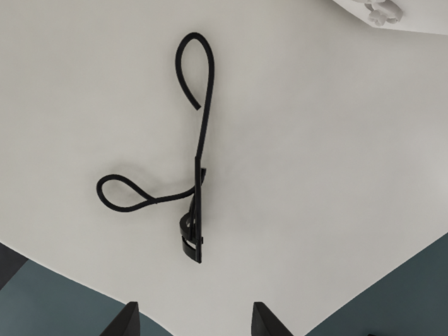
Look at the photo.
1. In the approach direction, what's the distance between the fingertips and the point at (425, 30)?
~3.8 centimetres
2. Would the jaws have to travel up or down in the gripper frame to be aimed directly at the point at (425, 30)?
up
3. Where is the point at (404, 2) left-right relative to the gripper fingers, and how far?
right: 6.2 centimetres
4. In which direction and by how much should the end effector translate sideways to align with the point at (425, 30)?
right: 7.7 centimetres
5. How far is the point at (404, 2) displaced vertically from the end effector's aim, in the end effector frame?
up: 9.7 centimetres
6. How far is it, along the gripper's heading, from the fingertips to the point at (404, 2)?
~2.8 centimetres
